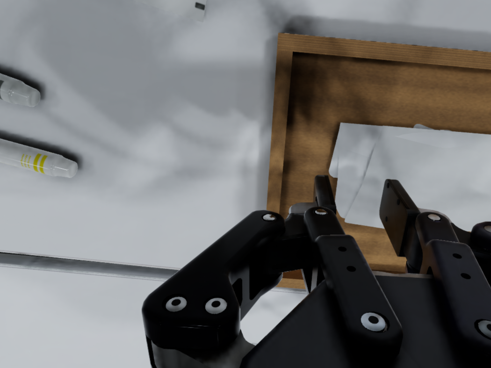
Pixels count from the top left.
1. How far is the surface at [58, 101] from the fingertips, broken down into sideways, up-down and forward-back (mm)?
Left 176 mm; up 36 mm; forward 50 mm.
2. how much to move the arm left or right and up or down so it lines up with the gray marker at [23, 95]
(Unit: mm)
Left 187 mm; up 42 mm.
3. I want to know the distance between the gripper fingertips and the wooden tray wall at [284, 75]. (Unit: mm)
71 mm.
